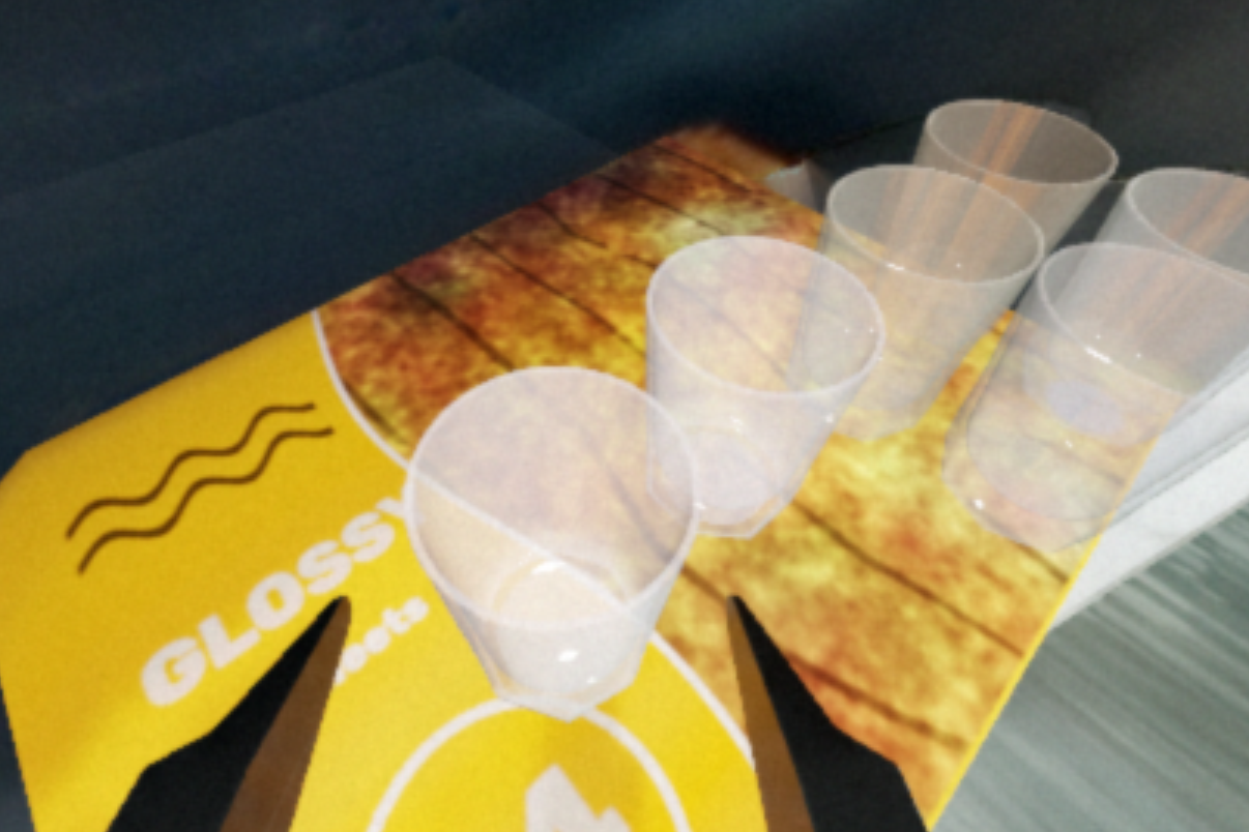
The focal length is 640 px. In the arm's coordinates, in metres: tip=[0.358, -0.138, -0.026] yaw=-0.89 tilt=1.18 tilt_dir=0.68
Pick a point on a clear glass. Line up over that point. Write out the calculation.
Clear glass: pixel (517, 504)
Going straight down, the gripper lands at: (546, 666)
Error right in the image ≈ -0.007 m
Error up in the image ≈ 0.030 m
Image right, in the arm's axes = (cos(yaw), sin(yaw)) = (cos(-0.89), sin(-0.89)) = (0.629, -0.777)
Image up, in the arm's axes = (-sin(yaw), cos(yaw)) = (0.777, 0.629)
Move = error right * image right + error up * image up = -0.007 * (0.629, -0.777) + 0.030 * (0.777, 0.629) = (0.019, 0.024) m
Target = tip + move = (0.358, -0.138) + (0.019, 0.024) = (0.377, -0.114) m
Distance to move = sqrt(0.019^2 + 0.024^2) = 0.031 m
Lined up before the move (within 0.02 m)? 0.031 >= 0.02, so no
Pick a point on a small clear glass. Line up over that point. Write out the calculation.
Small clear glass: pixel (731, 364)
Going straight down, the gripper lands at: (546, 666)
Error right in the image ≈ 0.051 m
Error up in the image ≈ 0.076 m
Image right, in the arm's axes = (cos(yaw), sin(yaw)) = (cos(-0.89), sin(-0.89)) = (0.629, -0.777)
Image up, in the arm's axes = (-sin(yaw), cos(yaw)) = (0.777, 0.629)
Move = error right * image right + error up * image up = 0.051 * (0.629, -0.777) + 0.076 * (0.777, 0.629) = (0.091, 0.008) m
Target = tip + move = (0.358, -0.138) + (0.091, 0.008) = (0.449, -0.130) m
Distance to move = sqrt(0.091^2 + 0.008^2) = 0.091 m
Lined up before the move (within 0.02 m)? 0.091 >= 0.02, so no
